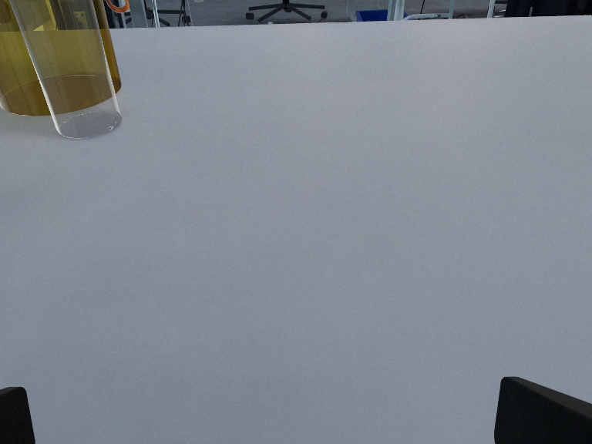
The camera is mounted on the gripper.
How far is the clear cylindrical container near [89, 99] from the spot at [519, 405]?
467 millimetres or so.
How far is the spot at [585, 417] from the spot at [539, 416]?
12 millimetres or so.
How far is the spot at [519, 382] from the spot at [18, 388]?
89 millimetres or so.
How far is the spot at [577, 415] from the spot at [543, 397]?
8 millimetres or so.
